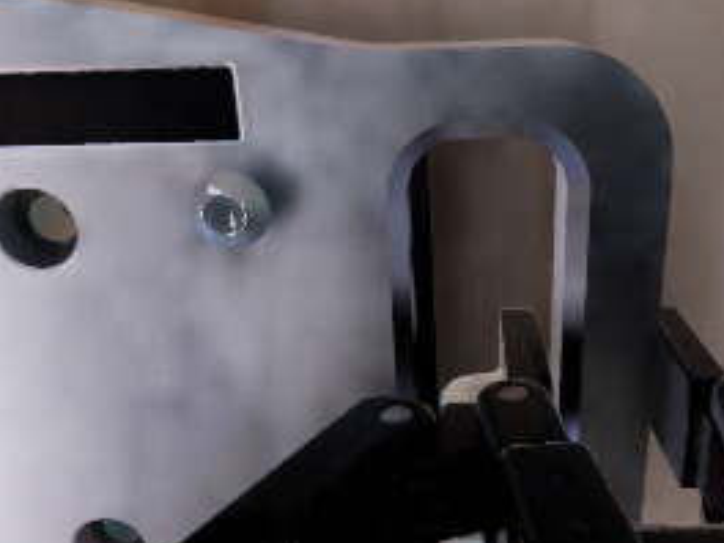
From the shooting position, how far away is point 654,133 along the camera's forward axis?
0.416 feet

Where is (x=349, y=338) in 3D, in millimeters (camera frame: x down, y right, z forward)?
(13, -2, 145)

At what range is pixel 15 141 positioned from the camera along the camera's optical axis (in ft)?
0.455

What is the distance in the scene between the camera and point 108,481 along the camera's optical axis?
160mm

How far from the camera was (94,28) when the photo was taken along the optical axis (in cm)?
13.1

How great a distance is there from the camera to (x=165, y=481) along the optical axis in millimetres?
159

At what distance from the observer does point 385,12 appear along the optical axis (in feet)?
0.540

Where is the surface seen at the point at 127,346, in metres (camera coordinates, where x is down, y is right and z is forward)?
(0.015, -0.043, 0.150)

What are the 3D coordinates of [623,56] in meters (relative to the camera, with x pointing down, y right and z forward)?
(-0.046, 0.057, 0.166)

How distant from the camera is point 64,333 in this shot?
0.492 ft

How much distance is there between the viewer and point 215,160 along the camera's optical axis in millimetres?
136

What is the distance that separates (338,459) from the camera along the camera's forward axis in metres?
0.105
